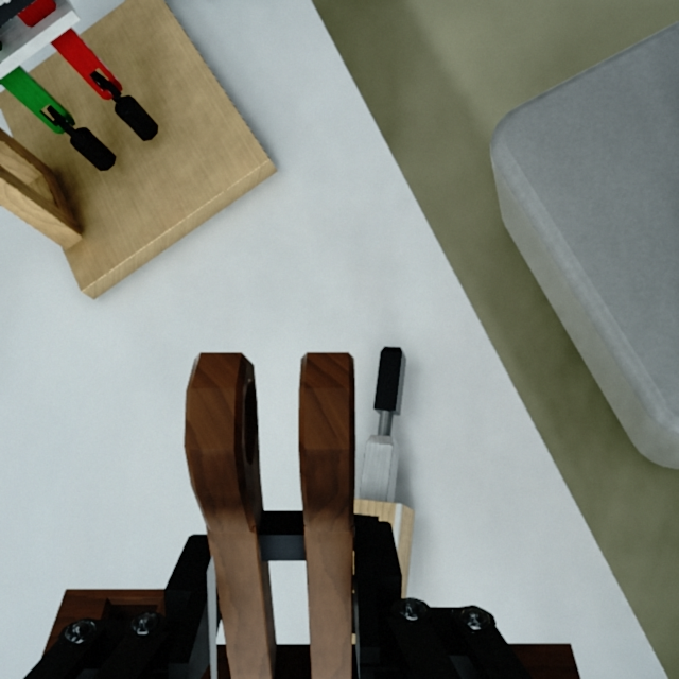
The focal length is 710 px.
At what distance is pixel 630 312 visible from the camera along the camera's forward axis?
787mm

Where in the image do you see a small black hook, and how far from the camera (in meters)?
(151, 127), 0.388 meters

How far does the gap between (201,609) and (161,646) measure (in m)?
0.01

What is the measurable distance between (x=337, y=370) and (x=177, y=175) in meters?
0.31

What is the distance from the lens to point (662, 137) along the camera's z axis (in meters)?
0.84

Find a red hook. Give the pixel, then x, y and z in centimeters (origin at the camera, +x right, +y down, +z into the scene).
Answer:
(76, 54), at (-12.4, -13.4, 33.7)

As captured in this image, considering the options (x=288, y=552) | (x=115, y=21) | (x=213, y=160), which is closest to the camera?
(x=288, y=552)

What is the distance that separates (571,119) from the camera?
884 millimetres

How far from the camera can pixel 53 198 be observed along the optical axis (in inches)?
15.43

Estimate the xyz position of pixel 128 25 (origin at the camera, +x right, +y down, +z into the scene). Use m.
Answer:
(-0.130, -0.193, 0.441)

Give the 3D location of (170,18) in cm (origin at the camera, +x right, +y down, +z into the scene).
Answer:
(-10.2, -19.4, 43.2)

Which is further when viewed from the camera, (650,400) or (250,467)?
(650,400)

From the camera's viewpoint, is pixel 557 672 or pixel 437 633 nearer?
pixel 437 633

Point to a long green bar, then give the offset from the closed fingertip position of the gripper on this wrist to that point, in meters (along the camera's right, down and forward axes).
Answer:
(18, 80), offset (-0.139, -0.166, 0.186)

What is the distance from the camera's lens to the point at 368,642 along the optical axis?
110 mm

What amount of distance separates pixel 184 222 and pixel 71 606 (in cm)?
25.1

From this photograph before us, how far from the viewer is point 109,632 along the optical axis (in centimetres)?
12.2

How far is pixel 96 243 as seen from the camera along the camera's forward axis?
39.2 cm

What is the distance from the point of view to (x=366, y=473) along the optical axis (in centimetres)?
29.7

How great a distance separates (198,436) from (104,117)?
0.37 metres
